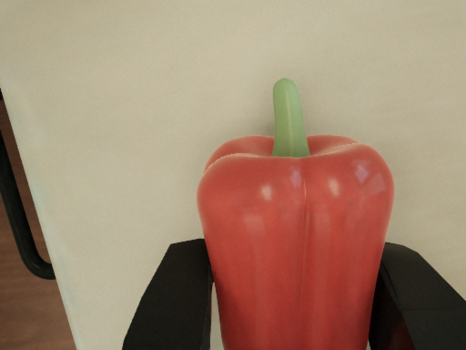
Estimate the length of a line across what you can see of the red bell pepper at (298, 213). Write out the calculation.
Physical size ≈ 4.1 cm
Edge pixels: (198, 213), (392, 213)
Size in pixels = 392 − 198 = 194 px
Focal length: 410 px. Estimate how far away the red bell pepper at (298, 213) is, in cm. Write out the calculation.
Depth = focal length × physical size ÷ size in pixels = 410 × 4.1 ÷ 194 = 8.7 cm
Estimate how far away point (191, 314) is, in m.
0.085
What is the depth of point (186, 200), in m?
0.135
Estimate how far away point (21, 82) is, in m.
0.133
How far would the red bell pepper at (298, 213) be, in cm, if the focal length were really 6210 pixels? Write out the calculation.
Depth = focal length × physical size ÷ size in pixels = 6210 × 4.1 ÷ 194 = 131.2 cm
